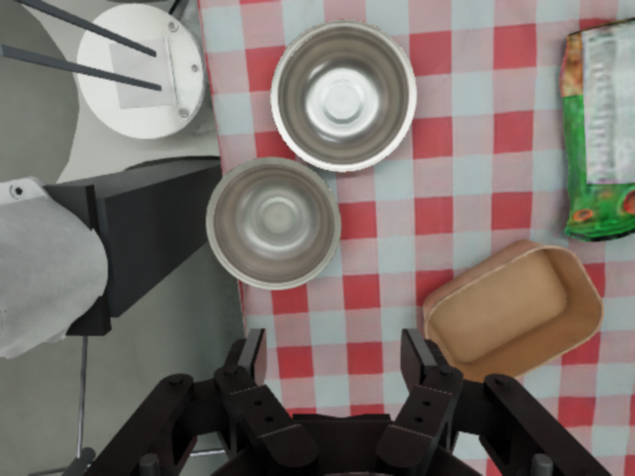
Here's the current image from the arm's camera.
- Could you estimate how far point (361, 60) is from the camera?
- Looks like 436 millimeters.
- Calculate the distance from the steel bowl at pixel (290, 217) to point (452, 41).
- 237 millimeters or so.
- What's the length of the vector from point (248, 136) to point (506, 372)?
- Best guess: 364 millimeters.
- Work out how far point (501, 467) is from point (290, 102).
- Looks like 365 millimeters.
